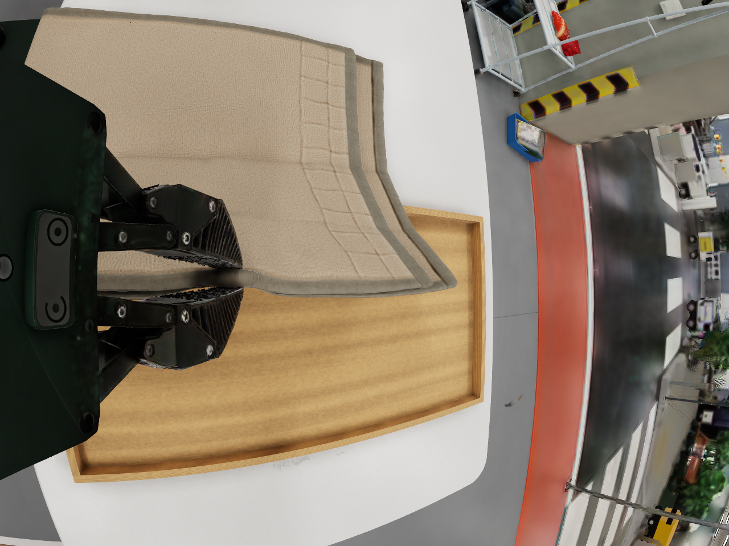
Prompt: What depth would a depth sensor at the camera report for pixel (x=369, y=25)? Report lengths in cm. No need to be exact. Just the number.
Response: 42

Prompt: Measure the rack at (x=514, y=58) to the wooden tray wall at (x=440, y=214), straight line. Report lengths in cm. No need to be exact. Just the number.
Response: 171

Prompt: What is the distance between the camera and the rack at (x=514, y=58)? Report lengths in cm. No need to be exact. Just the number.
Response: 159

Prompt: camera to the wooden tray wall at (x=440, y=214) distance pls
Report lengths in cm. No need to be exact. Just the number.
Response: 44

